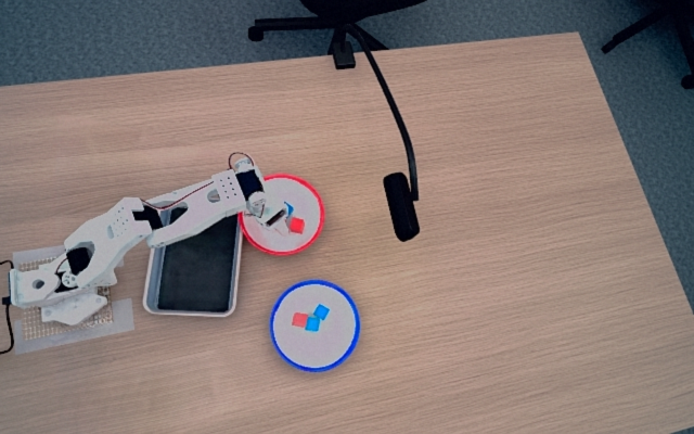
- how far away is the point at column 322, row 42 from the camera in this shot
- 1852 millimeters
- Can you tell me which is farther away, the white dish seen at column 304, row 356 or the point at column 477, row 71?
- the point at column 477, row 71
- Estimate depth: the point at column 621, row 347.
- 863 millimeters
